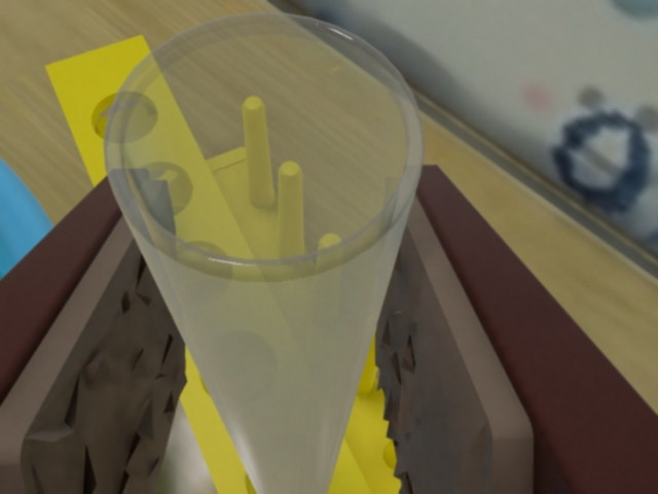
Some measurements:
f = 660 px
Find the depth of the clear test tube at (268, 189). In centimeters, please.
6.3
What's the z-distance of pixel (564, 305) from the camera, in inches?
11.3
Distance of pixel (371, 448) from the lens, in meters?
0.249
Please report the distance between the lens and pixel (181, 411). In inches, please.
10.2
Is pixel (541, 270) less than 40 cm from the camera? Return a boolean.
true
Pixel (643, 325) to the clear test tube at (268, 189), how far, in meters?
0.265
